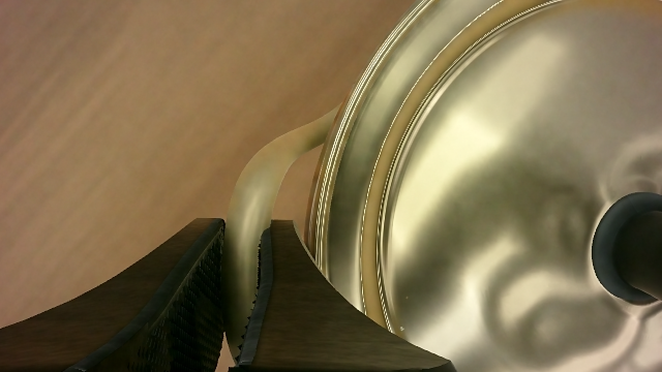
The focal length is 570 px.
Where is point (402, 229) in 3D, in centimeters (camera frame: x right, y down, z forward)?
(1.8, 1.1, 14.0)

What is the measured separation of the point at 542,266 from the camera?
0.457 ft

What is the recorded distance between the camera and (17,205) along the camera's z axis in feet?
0.70

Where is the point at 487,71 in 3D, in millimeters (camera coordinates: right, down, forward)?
(39, -29, 141)

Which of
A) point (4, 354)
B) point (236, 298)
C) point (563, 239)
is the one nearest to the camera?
point (4, 354)

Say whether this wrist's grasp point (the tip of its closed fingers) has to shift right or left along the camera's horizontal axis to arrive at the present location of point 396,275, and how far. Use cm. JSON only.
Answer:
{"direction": "right", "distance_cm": 3.4}

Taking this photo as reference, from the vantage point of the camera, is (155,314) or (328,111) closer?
(155,314)

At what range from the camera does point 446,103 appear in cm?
14.1

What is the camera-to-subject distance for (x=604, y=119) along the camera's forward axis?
140 mm

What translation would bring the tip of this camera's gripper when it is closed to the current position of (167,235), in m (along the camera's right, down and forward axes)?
(-0.047, 0.004, 0.102)

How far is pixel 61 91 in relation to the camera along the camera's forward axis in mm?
214

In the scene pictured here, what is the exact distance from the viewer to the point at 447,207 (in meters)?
0.14

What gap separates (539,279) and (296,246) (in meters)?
0.07

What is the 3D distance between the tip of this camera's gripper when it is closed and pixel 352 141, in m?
0.04

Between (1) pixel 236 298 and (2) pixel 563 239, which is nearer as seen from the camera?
(1) pixel 236 298

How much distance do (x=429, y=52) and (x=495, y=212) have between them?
1.65 inches

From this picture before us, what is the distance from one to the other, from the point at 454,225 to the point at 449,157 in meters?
0.02

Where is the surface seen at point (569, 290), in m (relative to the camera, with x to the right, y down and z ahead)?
(0.059, 0.026, 0.141)

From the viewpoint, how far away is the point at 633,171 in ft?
0.46

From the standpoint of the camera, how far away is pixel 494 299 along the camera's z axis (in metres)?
0.14

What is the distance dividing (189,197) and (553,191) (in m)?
0.14

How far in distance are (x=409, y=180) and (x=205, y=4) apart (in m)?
0.13

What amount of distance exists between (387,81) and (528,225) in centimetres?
4.9

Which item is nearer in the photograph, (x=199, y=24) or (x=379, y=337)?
(x=379, y=337)

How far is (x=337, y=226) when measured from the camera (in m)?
0.13

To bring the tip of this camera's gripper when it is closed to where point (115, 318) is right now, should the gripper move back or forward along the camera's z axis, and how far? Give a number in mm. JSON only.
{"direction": "back", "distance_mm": 52}

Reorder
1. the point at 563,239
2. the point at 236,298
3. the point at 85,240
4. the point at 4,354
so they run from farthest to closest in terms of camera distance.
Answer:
1. the point at 85,240
2. the point at 563,239
3. the point at 236,298
4. the point at 4,354
